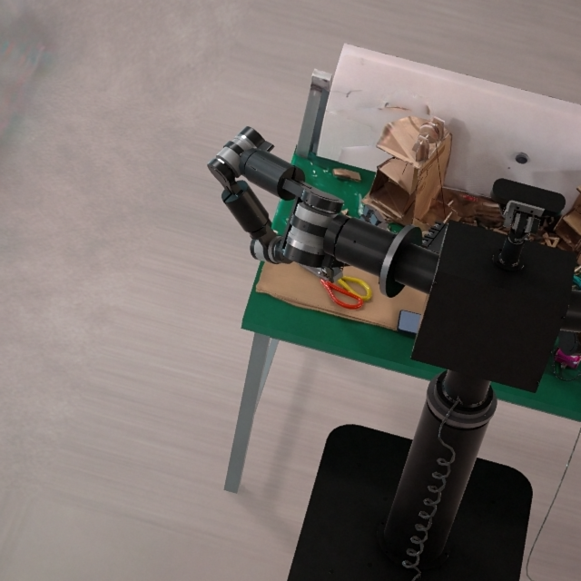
front-most of the brown cardboard model @ [411, 146], the point at [260, 167] = point at [260, 167]
front-most of the scissors @ [352, 295], the point at [320, 231] = point at [320, 231]
front-most of the point at [398, 475], the point at [300, 185] = point at [300, 185]
sensor-to-point at [339, 344] distance (m) = 4.3
estimated depth of the point at [439, 559] (m) = 4.3
